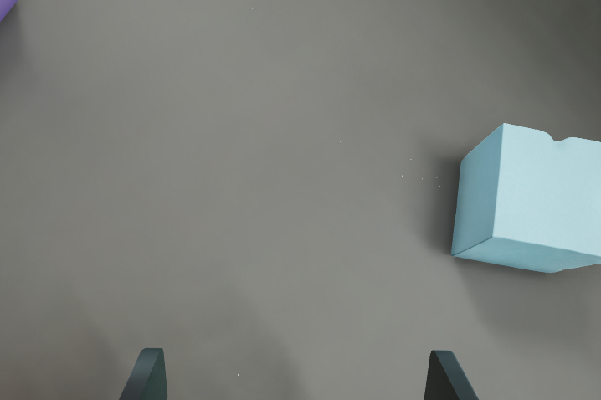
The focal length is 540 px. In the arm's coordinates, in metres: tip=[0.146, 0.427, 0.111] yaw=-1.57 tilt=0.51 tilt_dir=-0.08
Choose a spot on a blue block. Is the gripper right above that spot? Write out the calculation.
Blue block: at (515, 176)
Spot straight below the gripper: (278, 346)
Offset right in the image ≈ 0.114 m
Offset up in the image ≈ 0.082 m
Image right, in the arm's axes = (cos(yaw), sin(yaw)) = (cos(-1.57), sin(-1.57)) = (0.001, -1.000)
Image up, in the arm's axes = (-sin(yaw), cos(yaw)) = (1.000, 0.001)
Move = offset right × image right + offset up × image up = 0.114 × (0.001, -1.000) + 0.082 × (1.000, 0.001) = (0.082, -0.114) m
Target = tip + move = (0.146, 0.427) + (0.082, -0.114) = (0.228, 0.313) m
Distance to move = √(0.082² + (-0.114)²) = 0.140 m
Lined up (within 0.02 m)? 0.140 ≥ 0.02, so no
